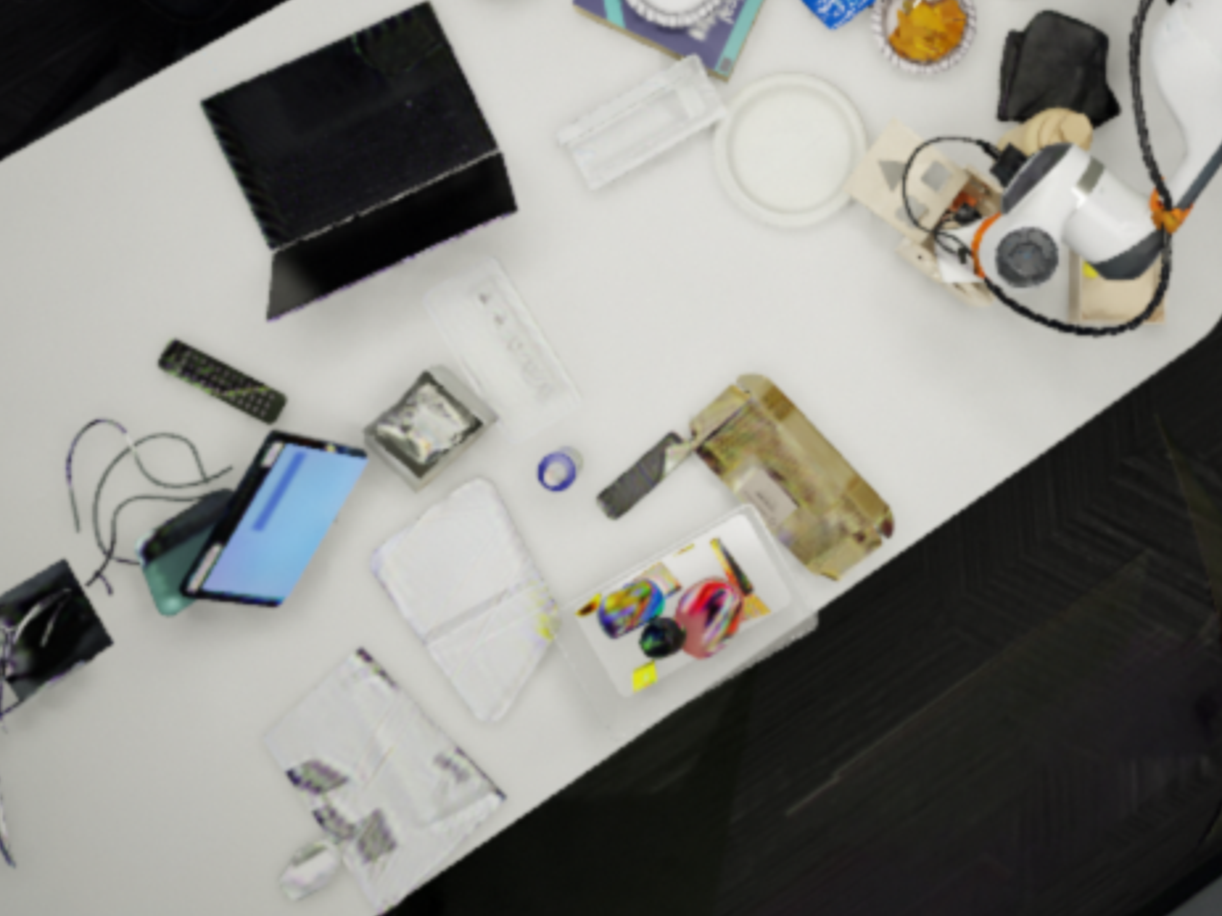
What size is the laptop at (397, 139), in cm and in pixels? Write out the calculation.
Physical span ≈ 34.9 cm
Edge pixels: (248, 205), (479, 103)
Apparent span = √((479 - 248)² + (205 - 103)²) = 253 px
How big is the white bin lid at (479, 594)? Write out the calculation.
Physical span ≈ 26.7 cm
Edge pixels: (423, 515), (532, 668)
Apparent span = √((532 - 423)² + (668 - 515)²) = 188 px
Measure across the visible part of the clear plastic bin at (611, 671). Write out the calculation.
Physical span ≈ 32.8 cm
Edge pixels: (578, 680), (786, 562)
Apparent span = √((786 - 578)² + (680 - 562)²) = 239 px
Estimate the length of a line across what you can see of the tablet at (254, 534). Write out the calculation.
Physical span ≈ 34.1 cm
Edge pixels: (160, 612), (359, 448)
Apparent span = √((359 - 160)² + (612 - 448)²) = 258 px
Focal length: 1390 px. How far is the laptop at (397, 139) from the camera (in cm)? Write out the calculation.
Depth = focal length × physical span / apparent span = 1390 × 34.9 / 253 = 191.7 cm
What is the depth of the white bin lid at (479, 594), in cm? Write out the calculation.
Depth = focal length × physical span / apparent span = 1390 × 26.7 / 188 = 197.4 cm
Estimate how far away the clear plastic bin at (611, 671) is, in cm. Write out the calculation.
Depth = focal length × physical span / apparent span = 1390 × 32.8 / 239 = 190.8 cm
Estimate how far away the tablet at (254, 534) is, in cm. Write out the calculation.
Depth = focal length × physical span / apparent span = 1390 × 34.1 / 258 = 183.7 cm
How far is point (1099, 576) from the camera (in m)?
2.81
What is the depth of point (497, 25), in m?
1.96
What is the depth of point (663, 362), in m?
2.00
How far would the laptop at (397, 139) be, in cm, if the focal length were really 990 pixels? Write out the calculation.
Depth = focal length × physical span / apparent span = 990 × 34.9 / 253 = 136.6 cm
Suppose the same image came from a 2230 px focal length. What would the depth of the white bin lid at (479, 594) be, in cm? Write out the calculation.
Depth = focal length × physical span / apparent span = 2230 × 26.7 / 188 = 316.7 cm
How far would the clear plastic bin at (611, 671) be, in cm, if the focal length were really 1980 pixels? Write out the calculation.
Depth = focal length × physical span / apparent span = 1980 × 32.8 / 239 = 271.7 cm
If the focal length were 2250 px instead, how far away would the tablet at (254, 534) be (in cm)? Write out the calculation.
Depth = focal length × physical span / apparent span = 2250 × 34.1 / 258 = 297.4 cm
